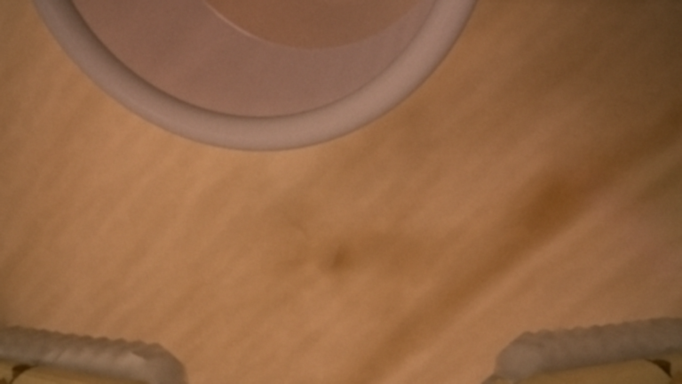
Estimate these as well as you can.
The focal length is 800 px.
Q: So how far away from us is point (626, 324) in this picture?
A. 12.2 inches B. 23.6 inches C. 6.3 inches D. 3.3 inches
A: C
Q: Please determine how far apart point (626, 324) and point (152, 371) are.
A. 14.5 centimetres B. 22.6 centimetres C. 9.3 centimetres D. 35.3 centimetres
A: C
